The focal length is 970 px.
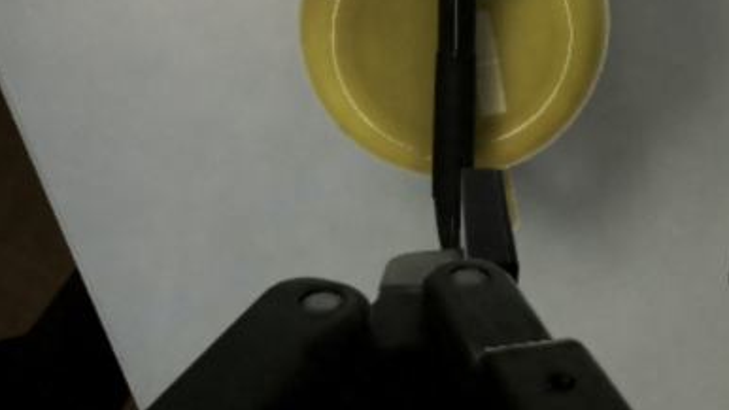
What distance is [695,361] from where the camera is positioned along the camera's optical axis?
0.396 meters

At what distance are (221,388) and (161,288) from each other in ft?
0.998

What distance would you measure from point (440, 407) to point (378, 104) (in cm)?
16.1

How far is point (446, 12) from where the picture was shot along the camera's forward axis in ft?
0.820

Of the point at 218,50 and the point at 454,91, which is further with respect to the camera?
the point at 218,50

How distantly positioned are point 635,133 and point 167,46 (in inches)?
6.96

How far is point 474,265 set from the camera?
12.5 cm

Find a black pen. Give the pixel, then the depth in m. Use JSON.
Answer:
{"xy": [456, 51], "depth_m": 0.253}

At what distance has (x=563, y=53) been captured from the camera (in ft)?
0.859

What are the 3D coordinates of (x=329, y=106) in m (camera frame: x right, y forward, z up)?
(-0.010, 0.275, 0.028)

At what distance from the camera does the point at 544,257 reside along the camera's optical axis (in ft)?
1.252

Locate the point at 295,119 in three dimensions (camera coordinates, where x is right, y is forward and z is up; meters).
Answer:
(-0.026, 0.366, 0.032)

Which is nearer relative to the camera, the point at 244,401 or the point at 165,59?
the point at 244,401

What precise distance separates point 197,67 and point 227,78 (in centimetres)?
1.2

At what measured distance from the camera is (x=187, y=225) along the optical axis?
38.6cm

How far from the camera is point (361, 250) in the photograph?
1.264ft

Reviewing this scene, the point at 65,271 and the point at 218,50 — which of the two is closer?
the point at 218,50

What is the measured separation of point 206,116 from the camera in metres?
0.368
